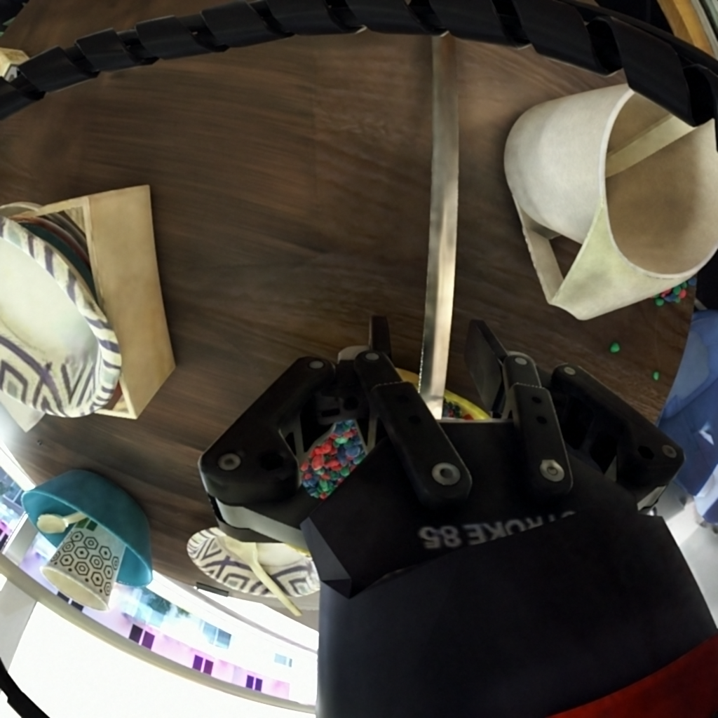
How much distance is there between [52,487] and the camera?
25.9 cm

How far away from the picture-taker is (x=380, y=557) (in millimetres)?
62

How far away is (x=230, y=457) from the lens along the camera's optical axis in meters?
0.080

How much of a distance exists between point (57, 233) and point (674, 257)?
299 millimetres

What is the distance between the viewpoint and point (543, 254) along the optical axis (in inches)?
6.90

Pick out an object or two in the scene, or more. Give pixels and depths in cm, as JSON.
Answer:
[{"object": "spoon", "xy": [252, 554], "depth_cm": 35.4}, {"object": "patterned paper cup", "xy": [79, 559], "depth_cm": 26.0}, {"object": "silver ladle", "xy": [444, 103], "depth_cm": 14.2}]

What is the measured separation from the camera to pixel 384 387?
99 millimetres

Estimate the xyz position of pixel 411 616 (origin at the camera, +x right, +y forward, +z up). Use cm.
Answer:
(0.7, 3.8, -3.2)

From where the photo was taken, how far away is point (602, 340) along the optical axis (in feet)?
0.769

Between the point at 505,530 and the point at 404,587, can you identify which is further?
the point at 505,530

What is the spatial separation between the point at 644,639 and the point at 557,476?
50 millimetres

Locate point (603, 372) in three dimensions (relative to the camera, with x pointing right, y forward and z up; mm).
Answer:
(194, 248, -11)

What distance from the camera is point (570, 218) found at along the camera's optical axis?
0.127 meters

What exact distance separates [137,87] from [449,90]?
18.3 cm

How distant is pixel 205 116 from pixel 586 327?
285 mm

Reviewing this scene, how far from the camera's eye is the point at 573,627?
0.028 meters

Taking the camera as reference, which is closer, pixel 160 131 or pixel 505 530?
pixel 505 530

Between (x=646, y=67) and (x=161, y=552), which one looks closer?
(x=646, y=67)
